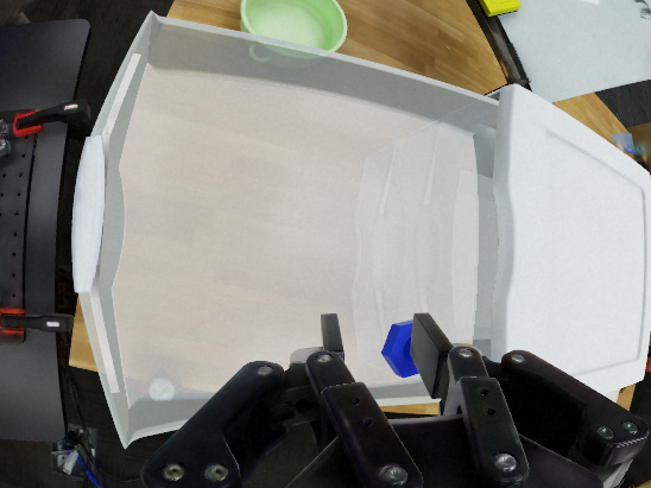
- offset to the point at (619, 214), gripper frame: Right by 0.310 m, up by 0.054 m, forward by 0.168 m
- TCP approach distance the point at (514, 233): 0.090 m
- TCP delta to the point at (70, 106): Left by 0.311 m, up by 0.160 m, forward by 0.262 m
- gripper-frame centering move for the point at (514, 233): Right by 0.118 m, up by 0.033 m
